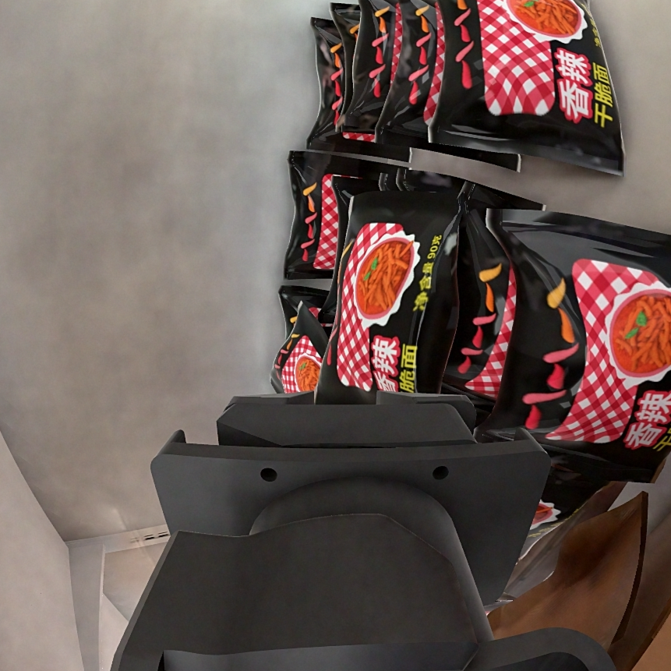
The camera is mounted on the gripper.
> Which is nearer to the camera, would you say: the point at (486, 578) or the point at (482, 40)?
It's the point at (486, 578).
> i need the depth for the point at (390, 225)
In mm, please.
Roughly 225 mm.
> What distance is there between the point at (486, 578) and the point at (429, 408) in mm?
Roughly 59 mm in a straight line.
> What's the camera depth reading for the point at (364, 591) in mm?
About 42 mm.
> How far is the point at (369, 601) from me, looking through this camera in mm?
Looks like 41 mm.
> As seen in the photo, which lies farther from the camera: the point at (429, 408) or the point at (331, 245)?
The point at (331, 245) is farther.
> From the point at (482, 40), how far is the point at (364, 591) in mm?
Best guess: 273 mm.
